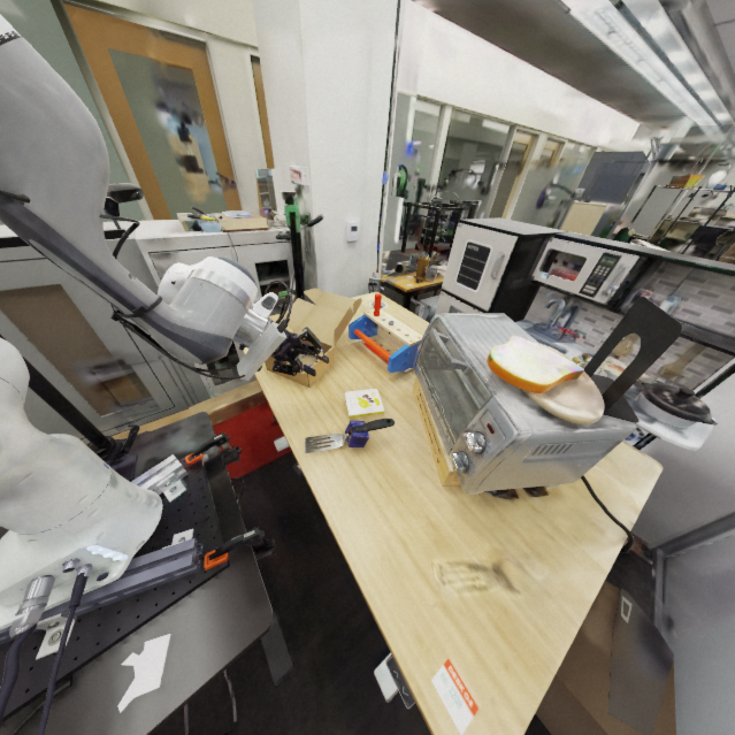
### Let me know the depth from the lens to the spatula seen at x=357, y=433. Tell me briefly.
About 584 millimetres.

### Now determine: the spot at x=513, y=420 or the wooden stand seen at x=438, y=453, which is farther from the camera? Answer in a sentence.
The wooden stand seen at x=438, y=453 is further away.

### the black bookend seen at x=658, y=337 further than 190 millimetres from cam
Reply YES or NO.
YES

